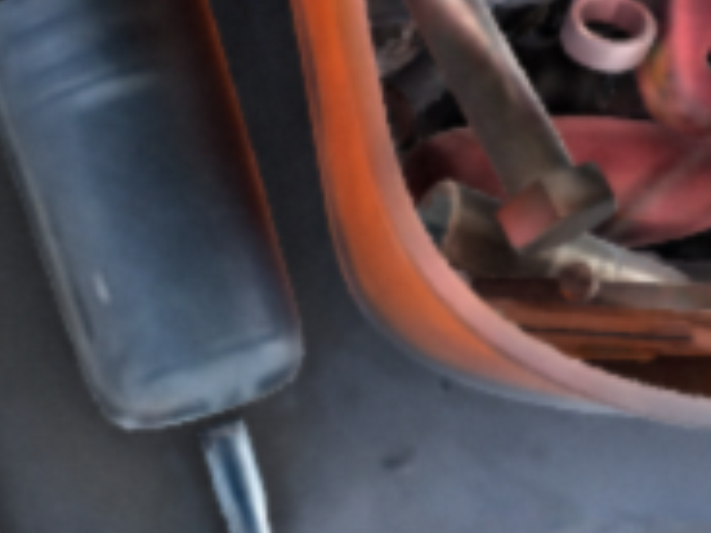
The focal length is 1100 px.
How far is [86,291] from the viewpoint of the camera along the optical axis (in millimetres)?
252

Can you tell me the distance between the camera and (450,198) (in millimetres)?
253

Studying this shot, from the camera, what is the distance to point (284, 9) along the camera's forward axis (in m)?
0.32

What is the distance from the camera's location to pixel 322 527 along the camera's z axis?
301 millimetres

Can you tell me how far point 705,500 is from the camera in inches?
12.68

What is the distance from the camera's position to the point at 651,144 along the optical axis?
28.5 centimetres

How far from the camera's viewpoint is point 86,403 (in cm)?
29.4

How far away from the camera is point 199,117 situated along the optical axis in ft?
0.84

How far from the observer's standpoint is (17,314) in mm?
294
